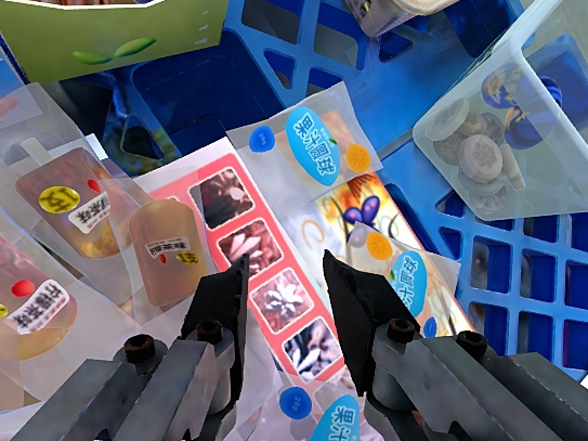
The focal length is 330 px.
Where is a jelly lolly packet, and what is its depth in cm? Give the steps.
Location: (162, 260)
Endpoints: (147, 174), (180, 302)
Size in pixels = sqrt((180 - 147)**2 + (302 - 174)**2) = 132 px
Actual size ~ 7.1 cm
Depth = focal length * actual size / size in pixels = 330 * 7.1 / 132 = 17.8 cm
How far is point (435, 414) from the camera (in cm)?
5.5
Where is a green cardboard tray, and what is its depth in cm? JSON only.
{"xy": [34, 30], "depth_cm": 18.3}
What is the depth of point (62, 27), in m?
0.182
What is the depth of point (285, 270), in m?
0.232
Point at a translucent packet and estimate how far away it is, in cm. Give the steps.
Location: (284, 142)
Endpoints: (285, 109), (325, 193)
Size in pixels = sqrt((325 - 285)**2 + (193 - 109)**2) = 93 px
Actual size ~ 7.0 cm
Depth = focal length * actual size / size in pixels = 330 * 7.0 / 93 = 24.8 cm
